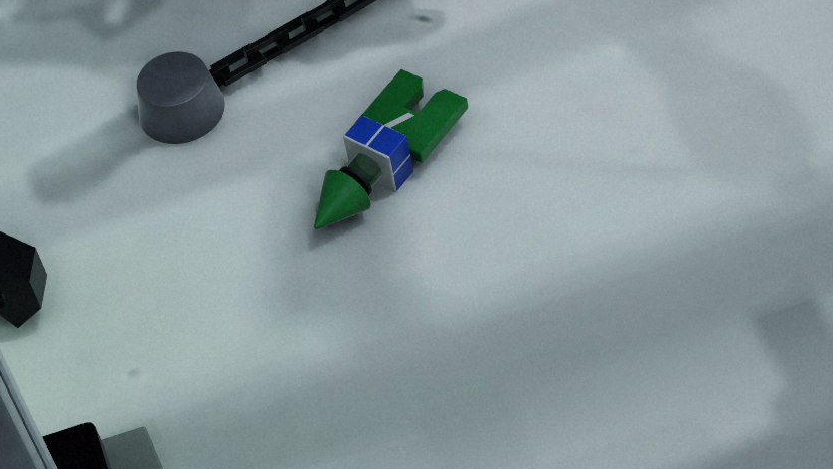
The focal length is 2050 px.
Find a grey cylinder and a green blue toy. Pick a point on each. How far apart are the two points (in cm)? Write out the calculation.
Grey cylinder: at (195, 102), depth ≈ 81.8 cm
Green blue toy: at (392, 146), depth ≈ 78.1 cm
Gap across the image ≈ 7.9 cm
Depth gap = 81.8 − 78.1 = 3.7 cm
Straight-line distance = √(gap across the image² + depth gap²) = √(7.9² + 3.7²) = 8.7 cm
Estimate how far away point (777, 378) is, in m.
0.714
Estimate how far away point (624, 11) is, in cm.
83.8
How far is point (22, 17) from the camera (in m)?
0.890
